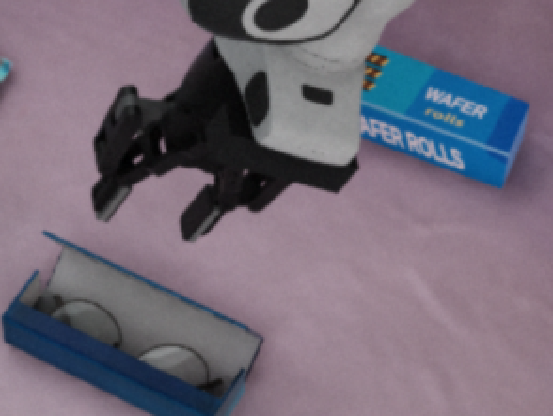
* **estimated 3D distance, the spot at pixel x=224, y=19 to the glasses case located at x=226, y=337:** 0.4 metres
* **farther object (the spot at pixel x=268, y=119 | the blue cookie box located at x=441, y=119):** the blue cookie box located at x=441, y=119
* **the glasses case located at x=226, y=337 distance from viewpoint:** 1.6 metres
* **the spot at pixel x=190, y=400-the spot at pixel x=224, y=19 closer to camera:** the spot at pixel x=224, y=19
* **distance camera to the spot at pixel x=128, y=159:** 1.5 metres
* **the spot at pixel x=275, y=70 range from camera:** 1.4 metres
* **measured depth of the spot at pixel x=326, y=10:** 1.3 metres
